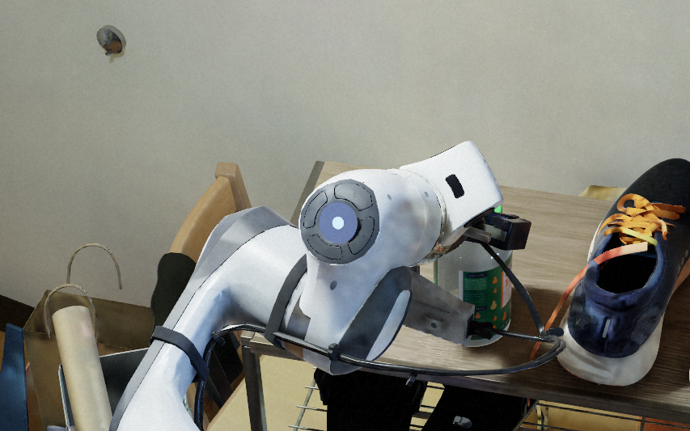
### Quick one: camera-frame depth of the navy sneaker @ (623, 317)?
~1.80 m

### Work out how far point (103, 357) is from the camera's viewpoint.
~2.31 m

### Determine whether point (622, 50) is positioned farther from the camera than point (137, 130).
nope

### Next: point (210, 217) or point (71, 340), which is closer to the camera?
point (71, 340)

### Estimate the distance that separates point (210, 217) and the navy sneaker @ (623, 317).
~1.20 m

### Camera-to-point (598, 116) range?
~2.74 m

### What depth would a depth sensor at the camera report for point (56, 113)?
~3.37 m

